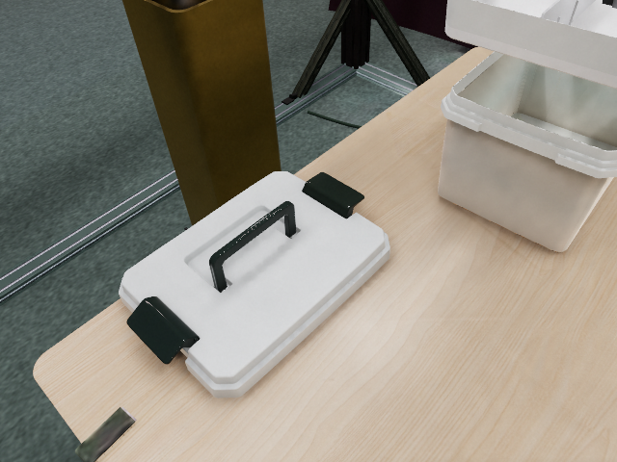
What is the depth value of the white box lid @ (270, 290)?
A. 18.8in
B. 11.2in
A.

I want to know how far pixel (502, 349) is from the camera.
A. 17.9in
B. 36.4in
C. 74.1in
A.

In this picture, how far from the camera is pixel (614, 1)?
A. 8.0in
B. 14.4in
B.

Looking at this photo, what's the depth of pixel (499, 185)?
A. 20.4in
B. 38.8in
A.

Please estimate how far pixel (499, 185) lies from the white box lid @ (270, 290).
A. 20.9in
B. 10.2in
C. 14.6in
B.

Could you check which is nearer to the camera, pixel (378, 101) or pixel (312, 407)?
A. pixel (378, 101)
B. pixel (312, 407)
B.

